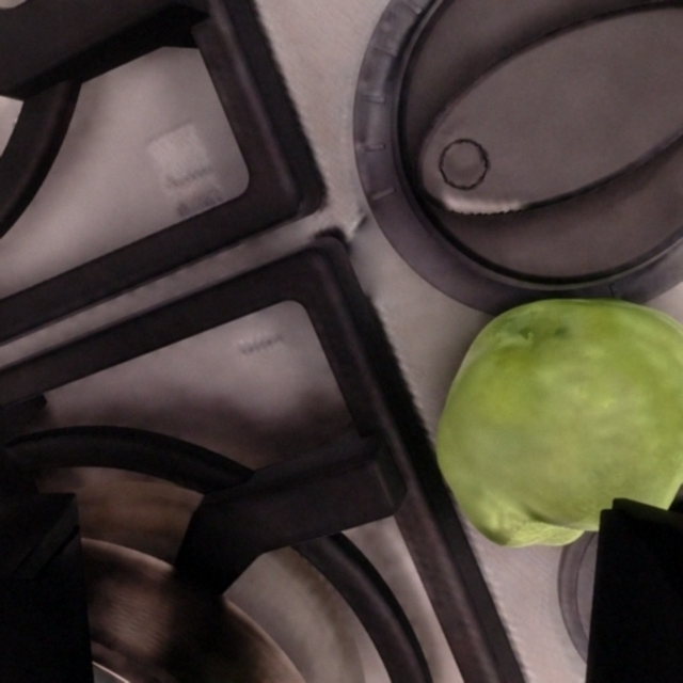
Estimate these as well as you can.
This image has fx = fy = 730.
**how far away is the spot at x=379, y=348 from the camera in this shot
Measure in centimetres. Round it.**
11 cm.

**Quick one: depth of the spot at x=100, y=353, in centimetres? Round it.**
12 cm.

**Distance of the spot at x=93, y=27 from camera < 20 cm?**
Yes.

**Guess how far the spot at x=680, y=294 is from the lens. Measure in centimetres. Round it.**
11 cm.

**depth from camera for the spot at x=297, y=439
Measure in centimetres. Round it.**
13 cm.

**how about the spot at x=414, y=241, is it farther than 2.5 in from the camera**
Yes.

